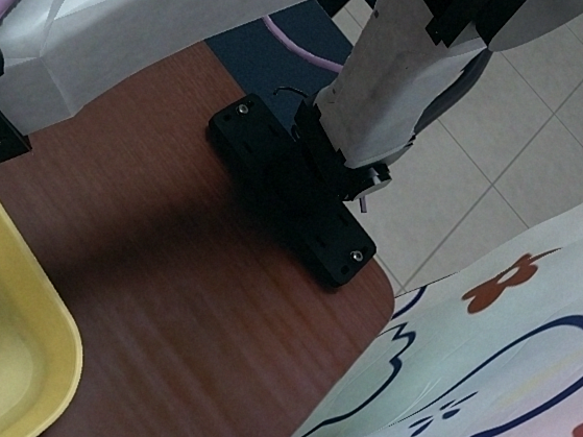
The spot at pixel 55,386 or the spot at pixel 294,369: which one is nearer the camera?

spot at pixel 55,386

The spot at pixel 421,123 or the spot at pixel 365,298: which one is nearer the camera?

spot at pixel 365,298

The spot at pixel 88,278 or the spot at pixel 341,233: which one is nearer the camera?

spot at pixel 88,278

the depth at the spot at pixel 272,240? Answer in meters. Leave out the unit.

0.609

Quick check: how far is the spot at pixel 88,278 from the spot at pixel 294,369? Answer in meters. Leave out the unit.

0.198

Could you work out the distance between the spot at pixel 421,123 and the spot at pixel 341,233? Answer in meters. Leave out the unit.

0.389

